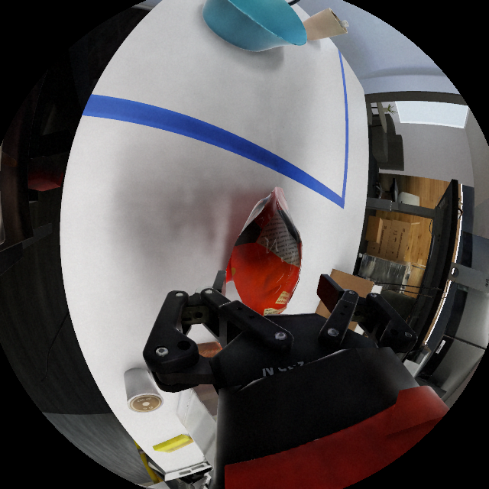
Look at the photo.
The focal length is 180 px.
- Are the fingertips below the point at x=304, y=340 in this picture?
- No.
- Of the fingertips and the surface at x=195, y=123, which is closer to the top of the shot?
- The surface at x=195, y=123 is nearer the top of the shot than the fingertips.
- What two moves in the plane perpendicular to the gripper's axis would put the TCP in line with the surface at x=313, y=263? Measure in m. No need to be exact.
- Aligning the claw with the surface at x=313, y=263 in the gripper frame takes 0.12 m to the right and 0.06 m down.
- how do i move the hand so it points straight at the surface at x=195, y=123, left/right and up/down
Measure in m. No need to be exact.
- Just 0.08 m to the left and 0.16 m up.
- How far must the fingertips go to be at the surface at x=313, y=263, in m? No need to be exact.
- 0.23 m in a straight line.
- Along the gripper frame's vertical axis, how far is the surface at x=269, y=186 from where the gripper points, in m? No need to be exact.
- I'd say 0.09 m up.
